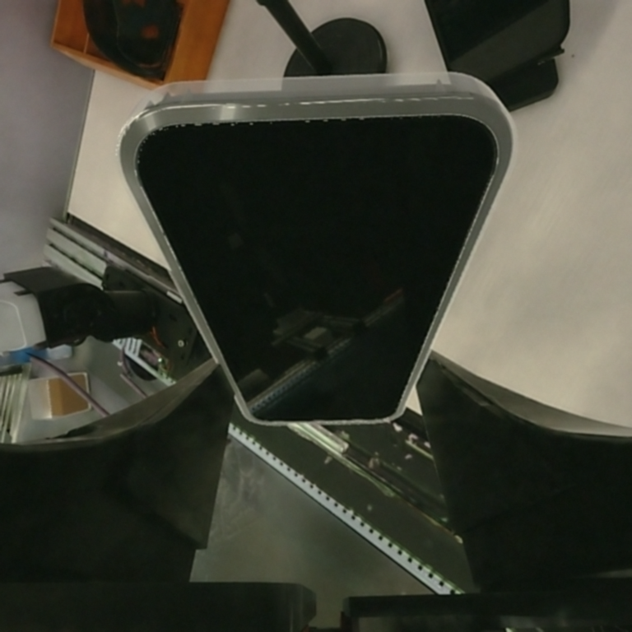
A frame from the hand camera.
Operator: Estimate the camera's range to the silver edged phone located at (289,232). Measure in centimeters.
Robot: Looks like 8.0 cm.
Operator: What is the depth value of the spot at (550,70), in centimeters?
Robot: Maybe 27.6 cm.
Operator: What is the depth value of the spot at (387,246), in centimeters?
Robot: Depth: 8.4 cm.
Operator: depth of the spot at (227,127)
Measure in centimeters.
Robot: Estimated at 6.2 cm.
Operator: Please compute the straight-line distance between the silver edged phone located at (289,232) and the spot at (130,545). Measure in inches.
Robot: About 3.0 in.
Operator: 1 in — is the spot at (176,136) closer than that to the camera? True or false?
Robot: false
